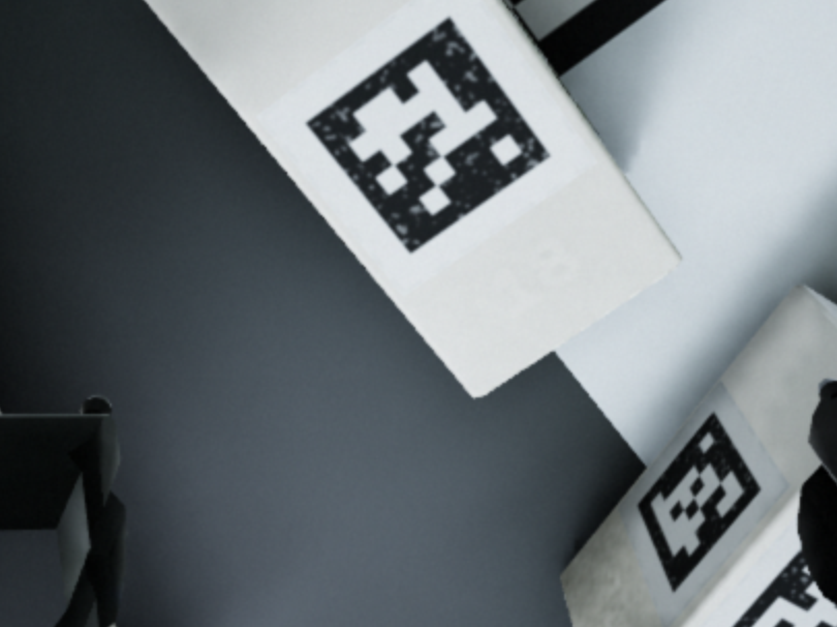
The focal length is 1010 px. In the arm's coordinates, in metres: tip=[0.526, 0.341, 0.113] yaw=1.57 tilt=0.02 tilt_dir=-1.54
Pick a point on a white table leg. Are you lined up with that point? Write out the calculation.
White table leg: at (368, 23)
Where the gripper would land: (443, 312)
Error right in the picture ~ -0.008 m
Error up in the picture ~ 0.033 m
Picture right, in the arm's axes = (cos(yaw), sin(yaw)) = (cos(1.57), sin(1.57)) = (0.001, 1.000)
Picture up, in the arm's axes = (-sin(yaw), cos(yaw)) = (-1.000, 0.001)
Move = error right * picture right + error up * picture up = -0.008 * (0.001, 1.000) + 0.033 * (-1.000, 0.001) = (-0.033, -0.008) m
Goal = tip + move = (0.526, 0.341) + (-0.033, -0.008) = (0.493, 0.333) m
Distance to move = sqrt((-0.033)**2 + (-0.008)**2) = 0.034 m
Lined up (within 0.02 m)? 0.034 >= 0.02, so no
